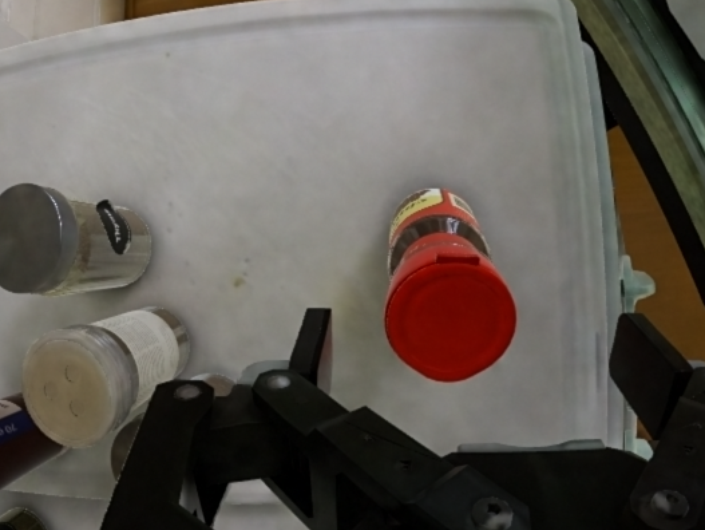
<question>Distance of the surface at column 573, row 288 from the lens (millimetres)?</question>
<answer>290 mm</answer>
<question>Distance of the surface at column 254, row 135 from the lens (millimetres)?</question>
<answer>291 mm</answer>
<question>Distance of the surface at column 668, row 474 from the lens (millimetres)?</question>
<answer>73 mm</answer>
<question>Distance of the surface at column 622, row 206 from the lens (millimetres)?</question>
<answer>1245 mm</answer>
<question>Distance of the surface at column 337, row 55 from the lens (millimetres)?</question>
<answer>290 mm</answer>
<question>Distance of the surface at column 387, row 435 from the lens (millimetres)?</question>
<answer>90 mm</answer>
<question>Estimate how far from the lens the surface at column 135, row 450 is. (Unit: millimetres)</question>
<answer>88 mm</answer>
<question>Let me check the distance from the surface at column 337, row 55 to the surface at column 622, row 206. (Unit: millimetres)</question>
<answer>1170 mm</answer>
